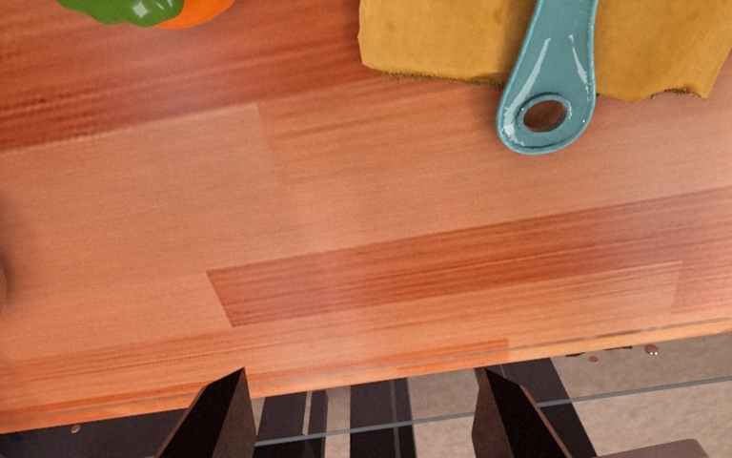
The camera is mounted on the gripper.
Tell me the distance from the viewpoint to the teal brush at (559, 26). Measure in inches.
Answer:
4.9 inches.
How far back from the lens is the spot at (675, 72)? Measure in inches.
Answer:
5.2 inches.
So which is further, the spot at (723, 403) or the spot at (688, 20)?
Answer:
The spot at (723, 403).
I want to know how far the spot at (192, 17) is from the camera. Measure in inches.
Answer:
4.3 inches.
I'd like the distance from the camera to the spot at (649, 429). Measure in inches.
Answer:
39.9 inches.
Please compare the spot at (517, 66) and the spot at (619, 411) and say which is nearer to the camera.
Answer:
The spot at (517, 66).
Give the 3D distance separating the spot at (688, 20) and the teal brush at (559, 26). Measure in inches.
Answer:
1.5 inches.
